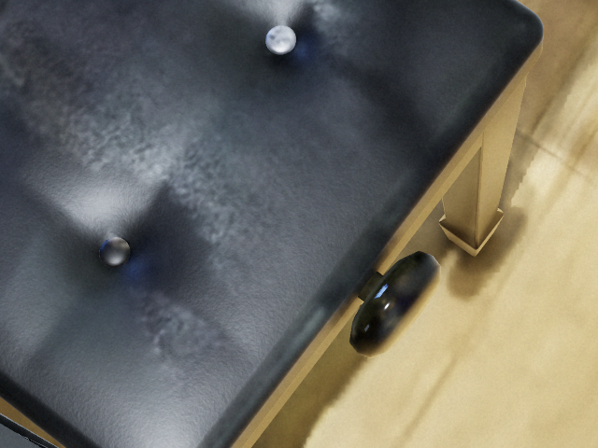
please estimate depth for the spot at (335, 294)
(in centimetres) Leave out the unit.
106.7
Find the distance between the spot at (188, 256) and the spot at (415, 34). (in centimetres) Leave out the unit.
17.6
How far off is the spot at (415, 34) from whoever took this picture? (in centimetres) Leave out the unit.
108.7
How much is the distance from the spot at (453, 370) to the spot at (177, 282)? (in centimetres) Leave out the unit.
50.4
Range to the spot at (555, 279)? (in centimetres) Leave out the unit.
153.8
How far does the camera sit from the spot at (177, 282)? (in centimetres) Leave out the unit.
106.8
